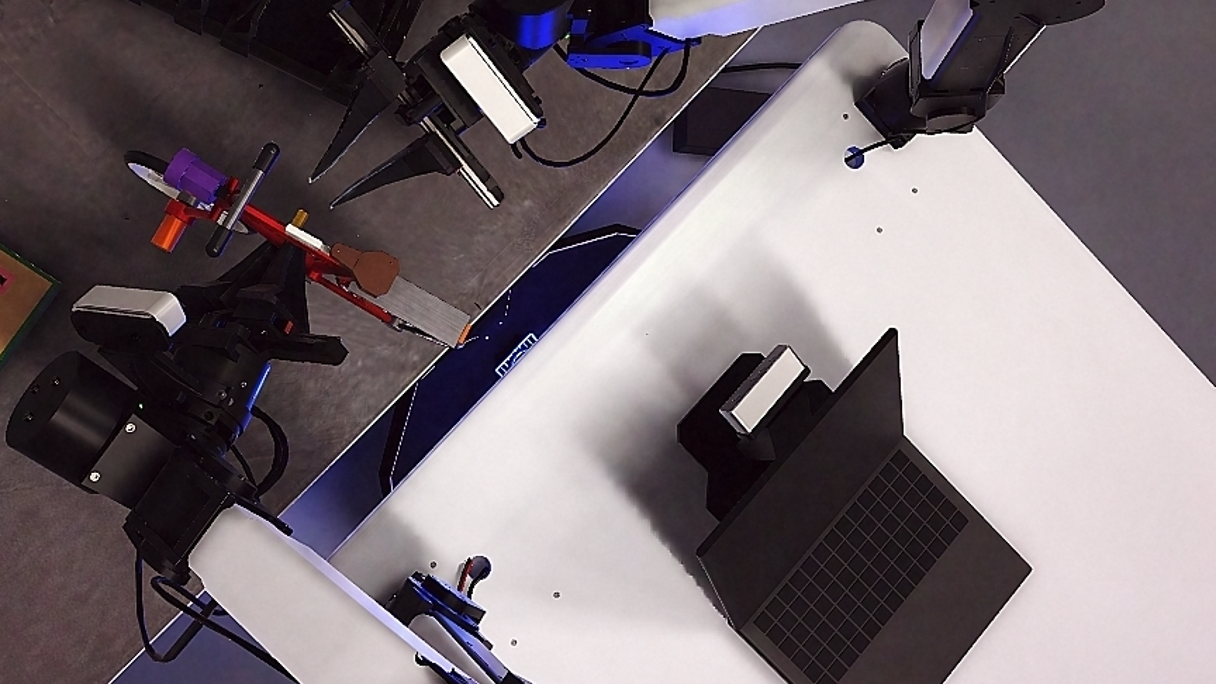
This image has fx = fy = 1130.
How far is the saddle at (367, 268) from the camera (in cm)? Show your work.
Actual size ~ 4.1 cm
Opposite edges: (330, 250), (392, 281)
Apparent size = sqrt((392 - 330)**2 + (281 - 250)**2) = 69 px
Distance = focal length * actual size / apparent size = 1130 * 4.1 / 69 = 67.1 cm
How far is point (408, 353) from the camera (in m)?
0.892
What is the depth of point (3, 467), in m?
0.827
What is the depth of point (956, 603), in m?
0.954
